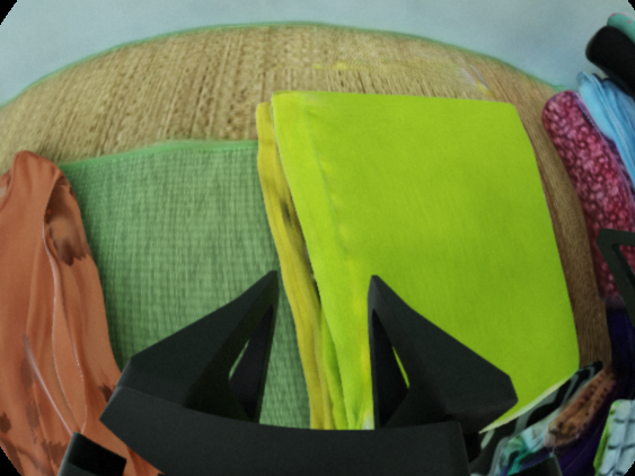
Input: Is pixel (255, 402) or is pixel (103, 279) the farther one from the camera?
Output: pixel (103, 279)
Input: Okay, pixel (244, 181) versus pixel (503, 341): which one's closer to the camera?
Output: pixel (503, 341)
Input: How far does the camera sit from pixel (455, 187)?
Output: approx. 181 mm
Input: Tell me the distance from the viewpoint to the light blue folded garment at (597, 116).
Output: approx. 174 mm
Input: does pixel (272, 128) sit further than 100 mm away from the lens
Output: yes
